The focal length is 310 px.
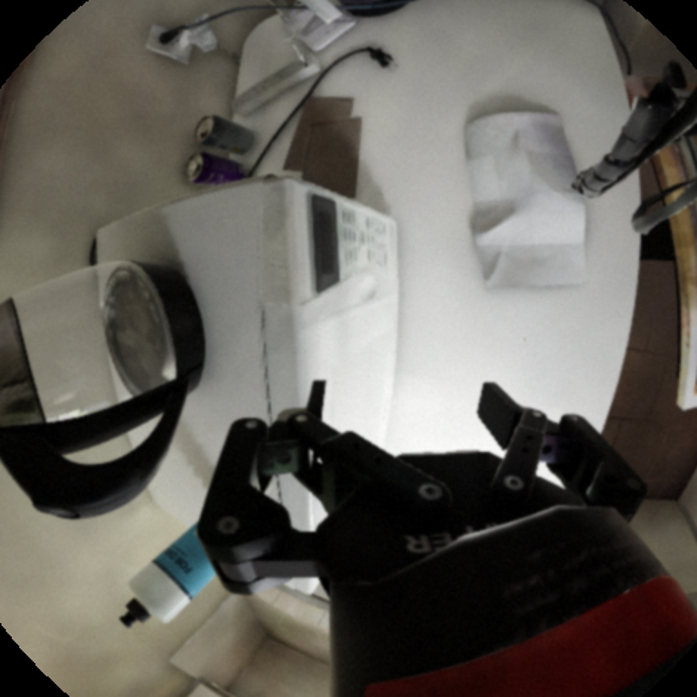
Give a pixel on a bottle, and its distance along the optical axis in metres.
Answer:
(161, 594), 0.194 metres

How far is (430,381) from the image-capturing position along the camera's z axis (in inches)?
20.41

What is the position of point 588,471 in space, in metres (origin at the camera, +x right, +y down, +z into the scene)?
(0.097, 0.050, 0.090)

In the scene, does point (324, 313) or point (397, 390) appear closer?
point (324, 313)

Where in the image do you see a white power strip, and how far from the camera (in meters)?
[273,84], 0.441 meters

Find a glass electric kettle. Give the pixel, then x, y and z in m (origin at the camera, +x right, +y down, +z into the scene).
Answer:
[31,349], at (-0.211, -0.001, 0.126)

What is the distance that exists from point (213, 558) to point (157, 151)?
2.068 feet

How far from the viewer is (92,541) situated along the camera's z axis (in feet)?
1.123

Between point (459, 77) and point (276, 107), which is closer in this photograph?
point (459, 77)

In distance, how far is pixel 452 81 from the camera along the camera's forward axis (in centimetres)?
35.4

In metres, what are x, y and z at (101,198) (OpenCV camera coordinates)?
(-0.398, -0.243, 0.339)

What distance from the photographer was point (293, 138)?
492mm

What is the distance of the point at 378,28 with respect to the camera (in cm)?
35.7

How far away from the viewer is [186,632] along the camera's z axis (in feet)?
1.667

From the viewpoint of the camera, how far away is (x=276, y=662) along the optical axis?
76.5 centimetres

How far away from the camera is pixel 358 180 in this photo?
473mm

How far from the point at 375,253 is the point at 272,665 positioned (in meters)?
1.510

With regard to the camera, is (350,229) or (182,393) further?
(350,229)

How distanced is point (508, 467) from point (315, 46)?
73.1 cm

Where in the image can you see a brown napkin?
(316, 104)

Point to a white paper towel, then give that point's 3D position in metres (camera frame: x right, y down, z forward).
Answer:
(504, 177), at (0.230, -0.256, 0.367)

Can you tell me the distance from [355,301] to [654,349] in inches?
54.27
